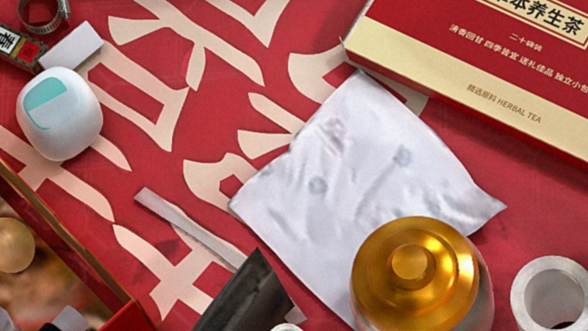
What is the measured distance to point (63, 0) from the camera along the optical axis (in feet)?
8.465

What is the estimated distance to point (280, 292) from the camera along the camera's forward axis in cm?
241.8

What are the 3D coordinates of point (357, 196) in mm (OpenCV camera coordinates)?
(49, 24, 2485)

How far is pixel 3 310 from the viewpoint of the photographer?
2.442 meters

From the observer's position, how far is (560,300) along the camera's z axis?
238.2cm

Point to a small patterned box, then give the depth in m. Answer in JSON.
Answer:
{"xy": [19, 42], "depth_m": 2.587}

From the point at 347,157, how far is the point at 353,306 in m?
0.160

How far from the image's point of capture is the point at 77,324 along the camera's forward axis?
2.466m

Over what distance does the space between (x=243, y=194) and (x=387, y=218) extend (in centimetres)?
11.7

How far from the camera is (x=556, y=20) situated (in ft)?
8.175

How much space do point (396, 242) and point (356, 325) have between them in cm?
11.2

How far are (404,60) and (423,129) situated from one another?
0.056 metres

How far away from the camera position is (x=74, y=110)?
2.511 m

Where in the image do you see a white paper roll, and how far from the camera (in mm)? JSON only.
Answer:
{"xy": [546, 279], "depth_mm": 2345}

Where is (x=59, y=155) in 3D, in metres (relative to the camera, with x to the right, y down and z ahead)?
(-0.184, -0.008, 2.527)

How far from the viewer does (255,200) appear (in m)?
2.502

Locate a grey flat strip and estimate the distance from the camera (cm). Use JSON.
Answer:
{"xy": [216, 246], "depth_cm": 249.6}
